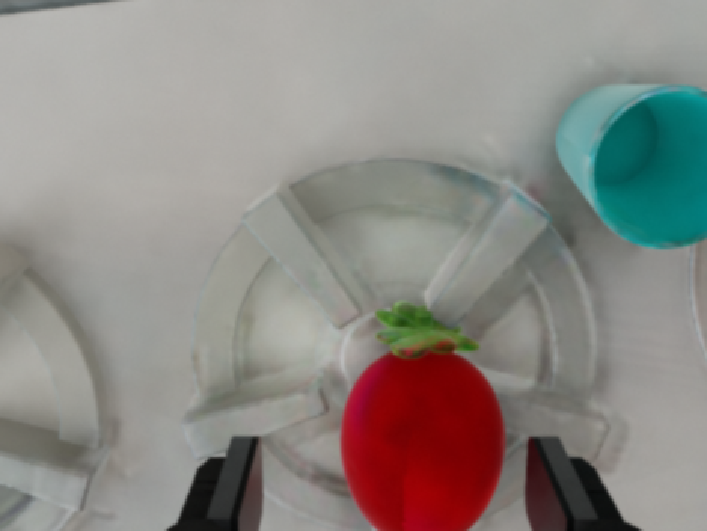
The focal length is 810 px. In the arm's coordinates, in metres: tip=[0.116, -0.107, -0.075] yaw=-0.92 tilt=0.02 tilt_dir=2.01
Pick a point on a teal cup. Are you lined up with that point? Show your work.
Teal cup: pixel (676, 180)
Spot straight below the gripper: (393, 448)
Gap right in the picture ~ 0.080 m
Gap up in the picture ~ 0.066 m
Picture right, in the arm's axes = (cos(yaw), sin(yaw)) = (cos(-0.92), sin(-0.92)) = (0.606, -0.796)
Picture up, in the arm's axes = (-sin(yaw), cos(yaw)) = (0.796, 0.606)
Move = gap right * picture right + gap up * picture up = 0.080 * (0.606, -0.796) + 0.066 * (0.796, 0.606) = (0.101, -0.024) m
New position = tip + move = (0.116, -0.107) + (0.101, -0.024) = (0.217, -0.131) m
Distance to move = sqrt(0.101**2 + (-0.024)**2) = 0.104 m
Lined up (within 0.02 m)? 0.104 >= 0.02, so no
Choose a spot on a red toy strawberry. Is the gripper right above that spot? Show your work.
Red toy strawberry: pixel (419, 468)
Spot straight below the gripper: (393, 448)
Gap right in the picture ~ 0.007 m
Gap up in the picture ~ -0.004 m
Picture right, in the arm's axes = (cos(yaw), sin(yaw)) = (cos(-0.92), sin(-0.92)) = (0.606, -0.796)
Picture up, in the arm's axes = (-sin(yaw), cos(yaw)) = (0.796, 0.606)
Move = gap right * picture right + gap up * picture up = 0.007 * (0.606, -0.796) + (-0.004) * (0.796, 0.606) = (0.001, -0.008) m
New position = tip + move = (0.116, -0.107) + (0.001, -0.008) = (0.117, -0.115) m
Distance to move = sqrt(0.001**2 + (-0.008)**2) = 0.008 m
Lined up (within 0.02 m)? 0.008 < 0.02, so yes
